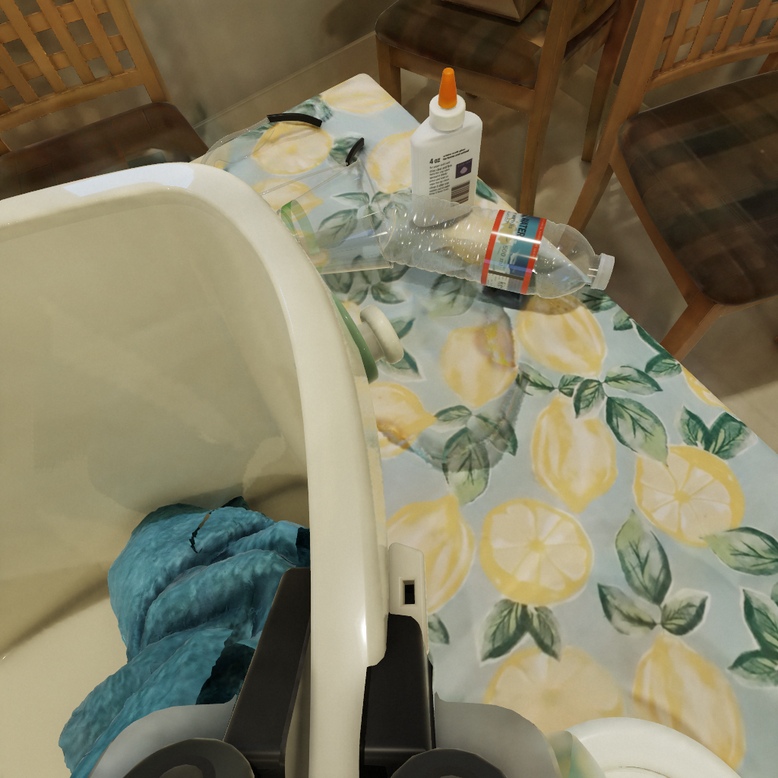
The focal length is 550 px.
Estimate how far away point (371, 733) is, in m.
0.05
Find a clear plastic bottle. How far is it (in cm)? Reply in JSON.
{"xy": [548, 264], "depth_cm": 44.3}
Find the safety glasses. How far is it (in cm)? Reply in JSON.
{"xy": [231, 153], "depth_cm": 57.8}
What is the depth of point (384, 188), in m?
0.56
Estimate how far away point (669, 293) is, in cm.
135.3
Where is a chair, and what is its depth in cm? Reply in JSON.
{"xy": [722, 177], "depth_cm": 91.2}
